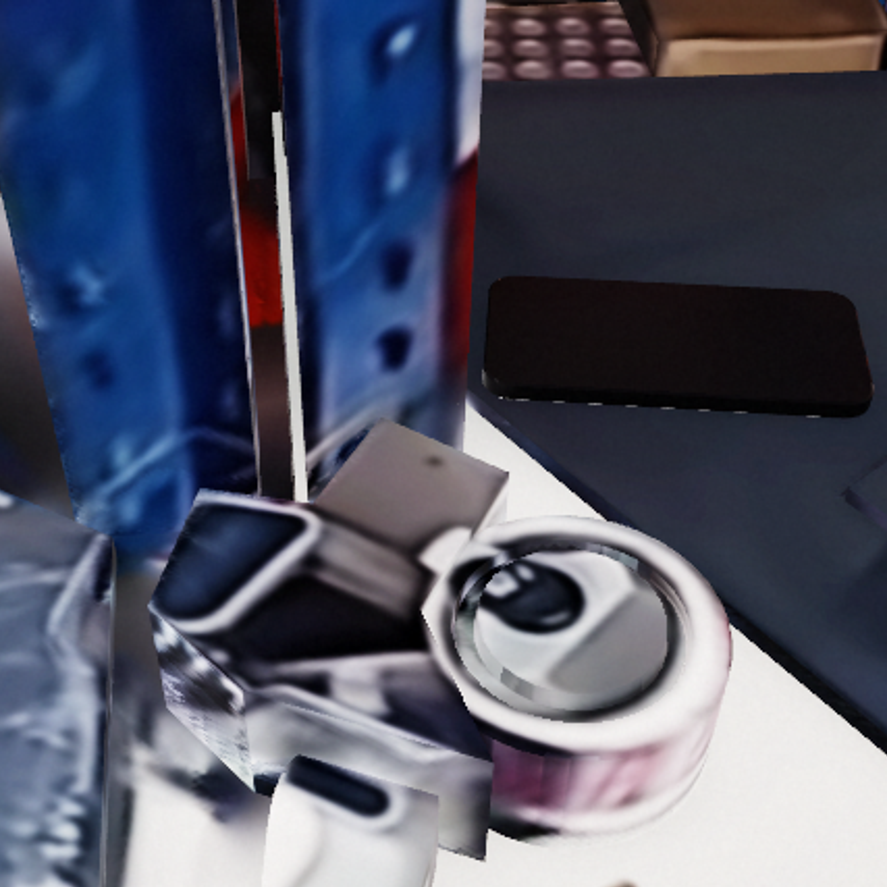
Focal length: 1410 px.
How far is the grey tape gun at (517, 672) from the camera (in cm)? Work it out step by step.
Real size ≈ 17.3 cm
Edge pixels: (214, 754), (726, 617)
Apparent size = sqrt((726 - 214)^2 + (754 - 617)^2) = 530 px
Distance from the camera = focal length * real size / apparent size = 1410 * 17.3 / 530 = 46.0 cm
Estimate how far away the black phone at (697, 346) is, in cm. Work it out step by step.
Real size ≈ 15.9 cm
Edge pixels: (486, 334), (865, 356)
Apparent size = sqrt((865 - 486)^2 + (356 - 334)^2) = 380 px
Distance from the camera = focal length * real size / apparent size = 1410 * 15.9 / 380 = 59.0 cm
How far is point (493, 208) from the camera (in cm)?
69.6
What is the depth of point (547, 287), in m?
0.633
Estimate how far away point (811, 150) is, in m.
0.727
